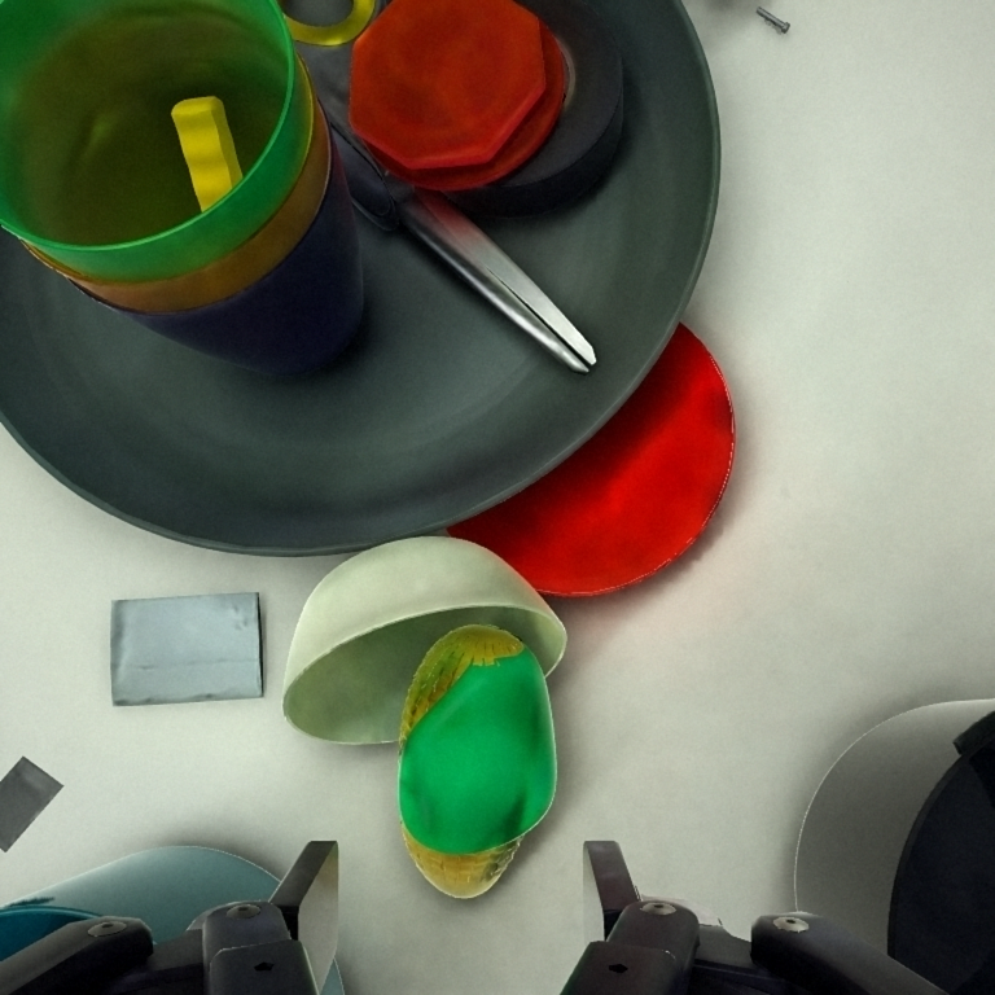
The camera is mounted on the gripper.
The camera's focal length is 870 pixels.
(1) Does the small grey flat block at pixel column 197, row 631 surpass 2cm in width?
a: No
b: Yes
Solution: b
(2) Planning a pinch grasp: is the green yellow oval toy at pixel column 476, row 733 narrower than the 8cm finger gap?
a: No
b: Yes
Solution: b
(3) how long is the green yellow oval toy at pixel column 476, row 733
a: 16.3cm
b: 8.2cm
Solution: b
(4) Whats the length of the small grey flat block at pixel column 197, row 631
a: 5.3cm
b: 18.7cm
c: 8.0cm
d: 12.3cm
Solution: a
